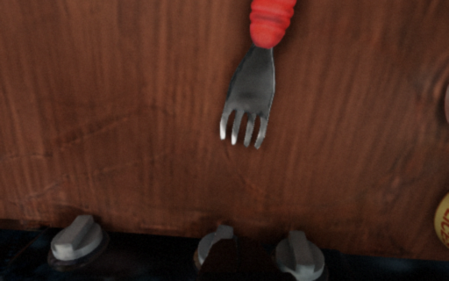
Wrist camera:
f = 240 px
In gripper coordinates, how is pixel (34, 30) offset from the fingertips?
10.8 cm left, 12.4 cm up and 1.2 cm forward

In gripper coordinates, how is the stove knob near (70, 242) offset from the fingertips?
9.8 cm left, 0.4 cm up and 0.7 cm forward

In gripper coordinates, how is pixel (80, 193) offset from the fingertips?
10.6 cm left, 2.4 cm up and 3.3 cm forward

